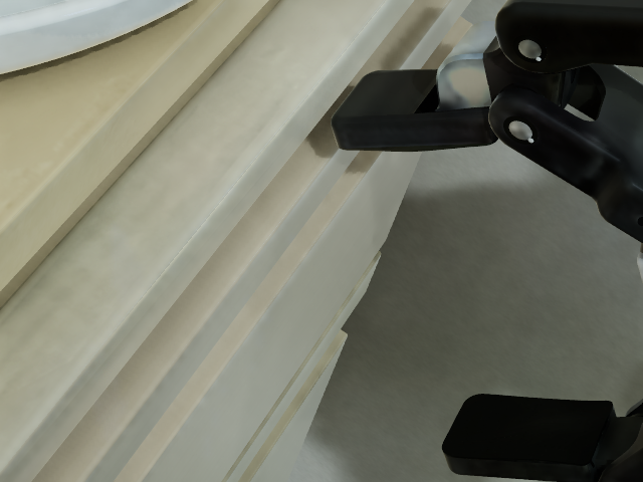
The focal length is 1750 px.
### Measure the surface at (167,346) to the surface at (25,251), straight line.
The straight-line distance between the surface at (167,346) and the surface at (25,251) is 0.061m.

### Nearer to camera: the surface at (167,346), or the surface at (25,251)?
Checking the surface at (167,346) against the surface at (25,251), the one with less depth is the surface at (25,251).

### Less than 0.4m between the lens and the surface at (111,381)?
yep

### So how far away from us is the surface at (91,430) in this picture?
The image puts the surface at (91,430) at a depth of 0.321m.

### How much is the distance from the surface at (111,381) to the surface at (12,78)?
The real-world distance between the surface at (111,381) and the surface at (12,78) is approximately 0.059m.

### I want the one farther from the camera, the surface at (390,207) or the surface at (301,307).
Between the surface at (390,207) and the surface at (301,307), the object deeper in the scene is the surface at (390,207).

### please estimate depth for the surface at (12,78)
Seen from the camera, the surface at (12,78) lies at a depth of 0.290m.

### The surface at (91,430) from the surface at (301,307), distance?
The Euclidean distance from the surface at (91,430) to the surface at (301,307) measures 0.148m.

